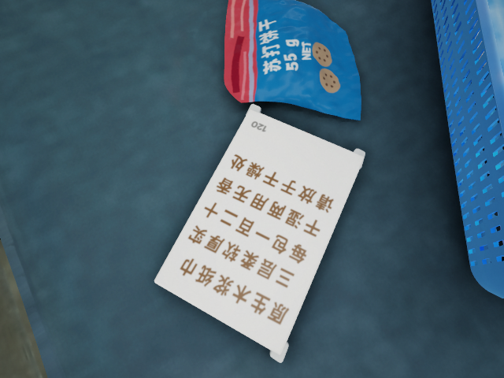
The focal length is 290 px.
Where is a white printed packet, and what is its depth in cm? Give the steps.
Pixel: (260, 268)
Edge pixels: (218, 320), (300, 130)
Size in pixels = sqrt((300 - 218)**2 + (320 - 130)**2) = 207 px
Real size ~ 14.4 cm
Depth = focal length * real size / size in pixels = 290 * 14.4 / 207 = 20.2 cm
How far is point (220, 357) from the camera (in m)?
0.20
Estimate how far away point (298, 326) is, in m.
0.20
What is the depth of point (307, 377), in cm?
18.9
